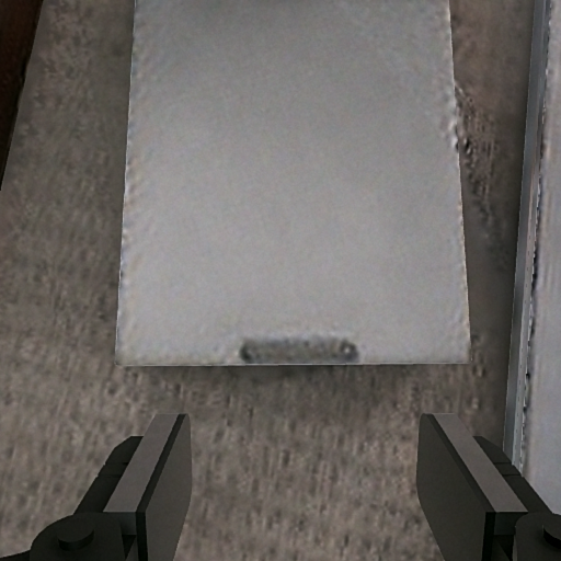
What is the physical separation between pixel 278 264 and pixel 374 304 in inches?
1.08

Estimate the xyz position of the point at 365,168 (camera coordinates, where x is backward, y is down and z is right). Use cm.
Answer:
(-14.7, -3.1, 2.4)

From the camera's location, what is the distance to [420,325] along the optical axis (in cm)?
14.2

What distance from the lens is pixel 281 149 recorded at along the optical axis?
0.145m

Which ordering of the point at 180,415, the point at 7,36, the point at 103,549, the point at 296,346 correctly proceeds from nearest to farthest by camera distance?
the point at 103,549
the point at 180,415
the point at 296,346
the point at 7,36

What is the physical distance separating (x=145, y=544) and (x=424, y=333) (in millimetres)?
88

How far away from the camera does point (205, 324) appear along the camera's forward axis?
5.30 inches

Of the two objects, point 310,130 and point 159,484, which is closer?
point 159,484

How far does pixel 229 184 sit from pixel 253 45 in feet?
0.136

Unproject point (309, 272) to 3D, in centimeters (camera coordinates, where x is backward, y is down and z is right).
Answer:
(-14.0, -0.2, 0.8)

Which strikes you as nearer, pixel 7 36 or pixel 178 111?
pixel 178 111

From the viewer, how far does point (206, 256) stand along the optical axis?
0.137 m

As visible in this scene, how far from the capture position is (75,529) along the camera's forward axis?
0.074m

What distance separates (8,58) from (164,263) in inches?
3.83

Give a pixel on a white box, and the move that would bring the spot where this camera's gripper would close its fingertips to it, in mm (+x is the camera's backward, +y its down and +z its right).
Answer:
[312, 142], offset (-29, -78, 3)

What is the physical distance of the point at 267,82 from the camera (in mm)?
147

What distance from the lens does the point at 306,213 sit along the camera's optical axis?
5.62 inches

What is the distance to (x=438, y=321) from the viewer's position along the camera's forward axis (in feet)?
0.467
